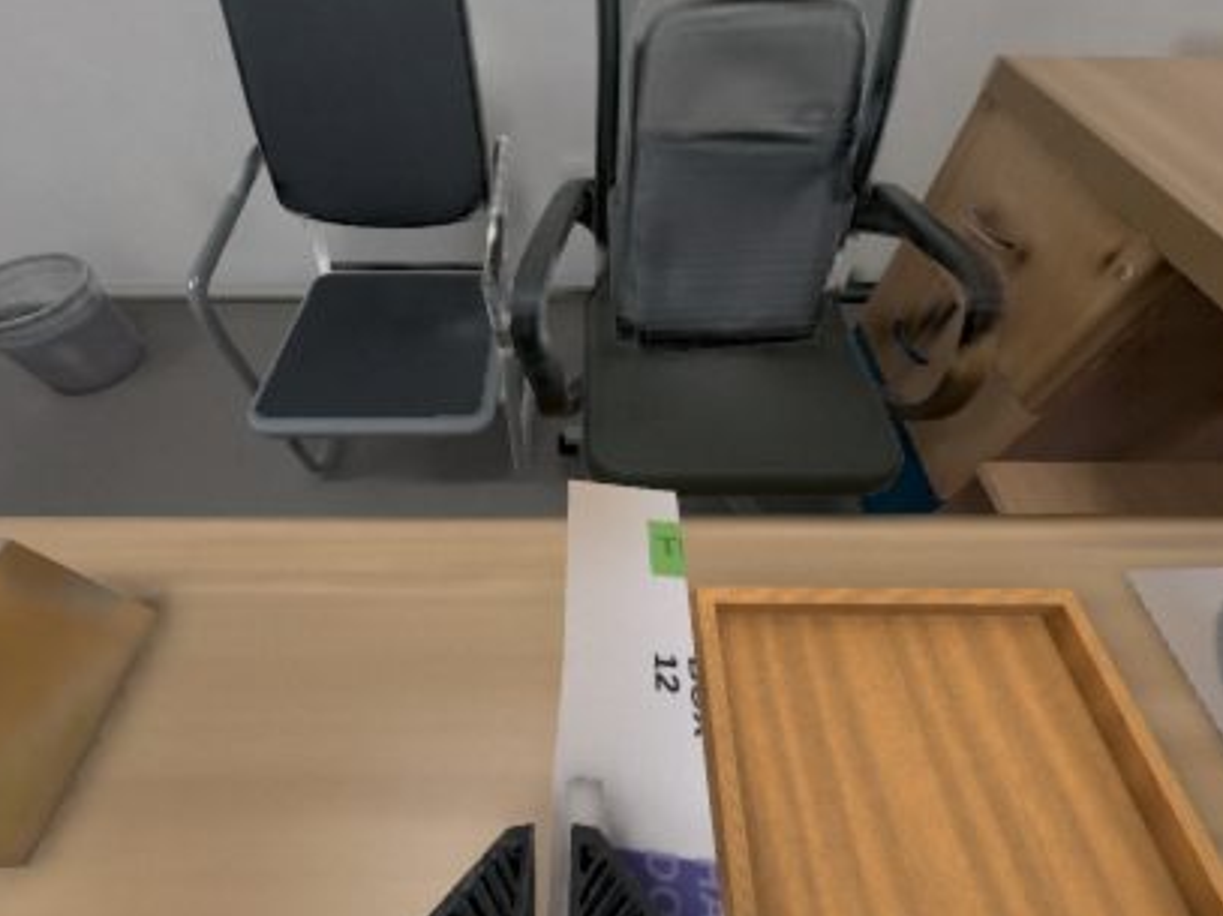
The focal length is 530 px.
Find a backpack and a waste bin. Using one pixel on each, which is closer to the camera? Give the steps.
Backpack: pixel (767, 70), depth: about 64.2 cm
Waste bin: pixel (52, 328), depth: about 118.9 cm
Depths: 64.2 < 118.9
Answer: backpack
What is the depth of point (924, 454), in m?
0.940
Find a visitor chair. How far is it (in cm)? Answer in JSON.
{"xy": [383, 358], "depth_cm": 97.3}
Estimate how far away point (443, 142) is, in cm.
92.6
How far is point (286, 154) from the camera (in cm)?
93.0
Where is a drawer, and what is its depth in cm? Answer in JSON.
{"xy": [1017, 202], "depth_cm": 73.9}
